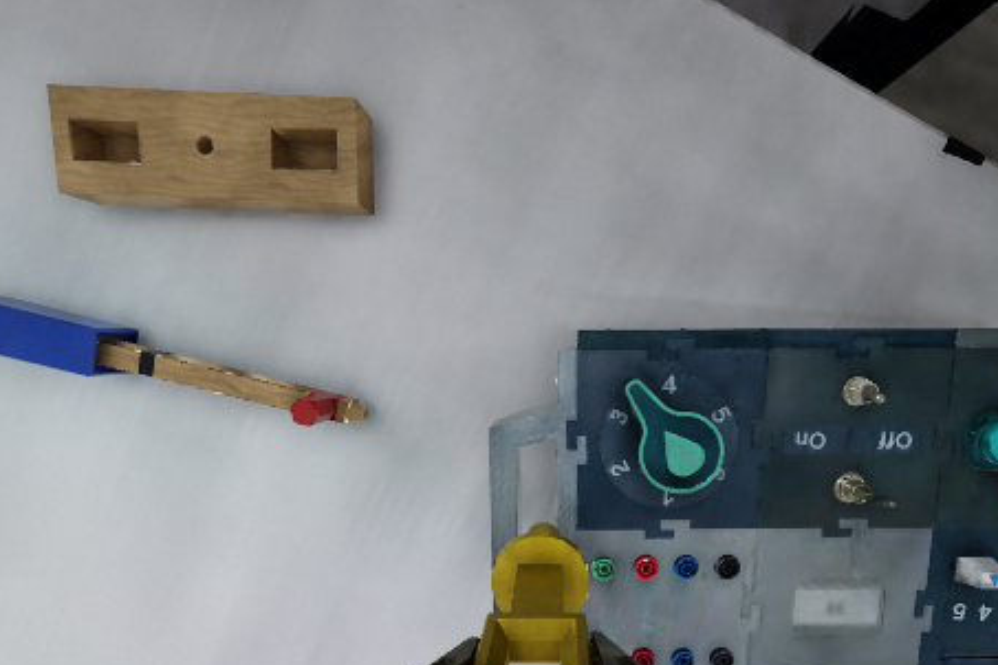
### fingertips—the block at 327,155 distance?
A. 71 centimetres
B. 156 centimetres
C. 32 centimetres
C

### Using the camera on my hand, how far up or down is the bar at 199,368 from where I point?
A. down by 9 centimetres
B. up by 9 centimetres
B

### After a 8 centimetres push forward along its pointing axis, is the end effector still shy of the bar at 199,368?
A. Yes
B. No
A

